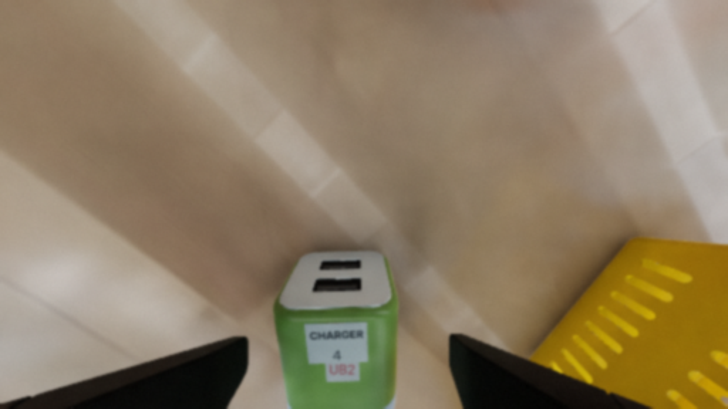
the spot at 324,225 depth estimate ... 7.7 cm.
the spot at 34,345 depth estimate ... 8.8 cm.
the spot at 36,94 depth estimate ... 6.4 cm.
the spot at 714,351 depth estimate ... 5.2 cm.
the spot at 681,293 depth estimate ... 6.2 cm.
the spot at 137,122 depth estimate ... 6.6 cm.
